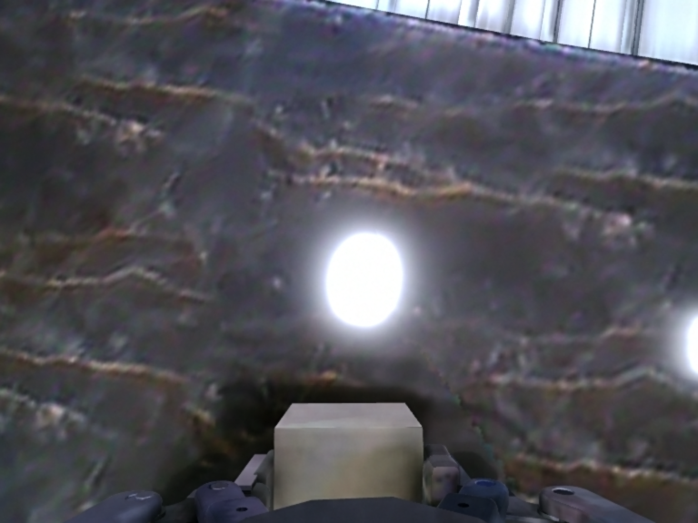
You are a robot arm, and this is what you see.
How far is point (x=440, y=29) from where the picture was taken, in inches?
10.3
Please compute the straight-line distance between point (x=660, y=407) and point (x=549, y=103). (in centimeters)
16.3
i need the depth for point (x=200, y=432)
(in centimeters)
22.9
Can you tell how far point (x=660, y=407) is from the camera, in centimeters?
23.2
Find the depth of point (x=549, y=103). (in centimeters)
25.4
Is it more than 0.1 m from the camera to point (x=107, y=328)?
yep
